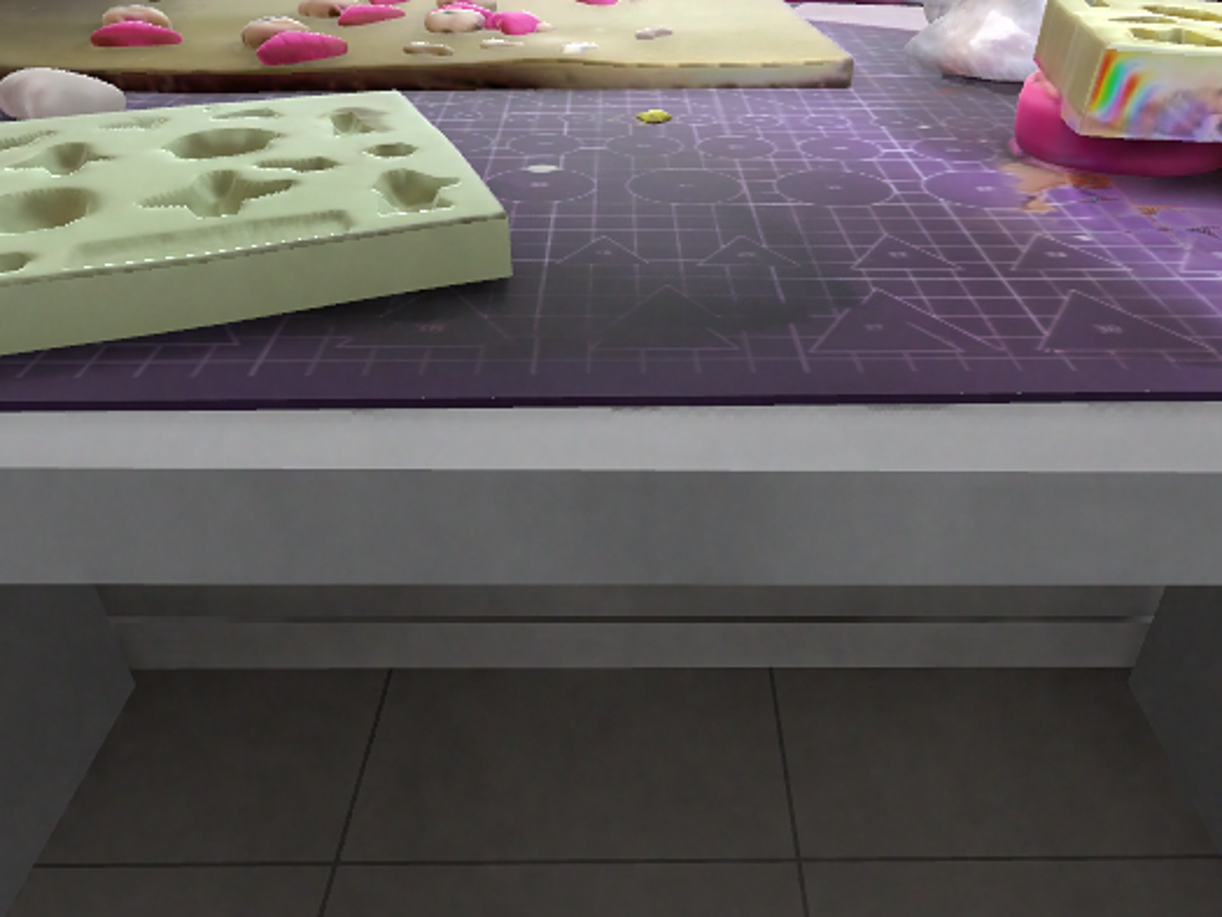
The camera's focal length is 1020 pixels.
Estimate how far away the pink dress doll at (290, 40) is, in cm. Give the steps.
Physical size ≈ 3.8 cm
Endpoints: (242, 40), (344, 40)
Size in the image = 344 − 242 = 102 px
Depth = focal length × physical size / size in the image = 1020 × 3.8 / 102 = 38.0 cm
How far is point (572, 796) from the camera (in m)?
1.057
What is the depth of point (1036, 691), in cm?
119.5
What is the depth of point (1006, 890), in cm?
97.7
